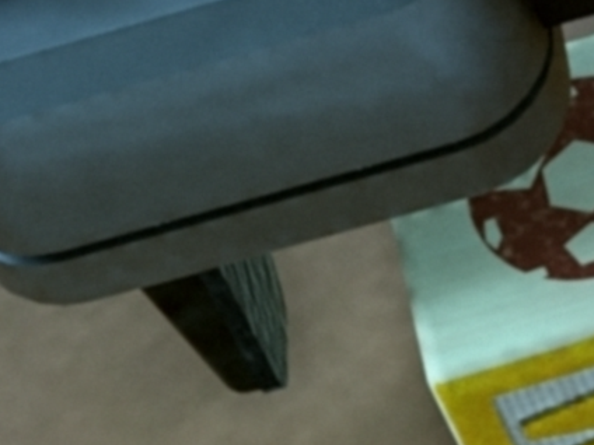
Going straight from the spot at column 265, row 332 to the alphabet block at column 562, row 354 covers 27 mm.
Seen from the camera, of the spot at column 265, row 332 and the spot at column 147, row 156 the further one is the spot at column 265, row 332.
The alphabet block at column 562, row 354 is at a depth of 462 mm.
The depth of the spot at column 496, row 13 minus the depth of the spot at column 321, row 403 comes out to -145 mm.
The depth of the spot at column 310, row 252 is 510 mm.
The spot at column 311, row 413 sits 501 mm from the camera.
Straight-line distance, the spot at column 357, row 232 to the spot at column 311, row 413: 19 mm.
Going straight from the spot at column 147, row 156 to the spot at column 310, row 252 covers 152 mm.
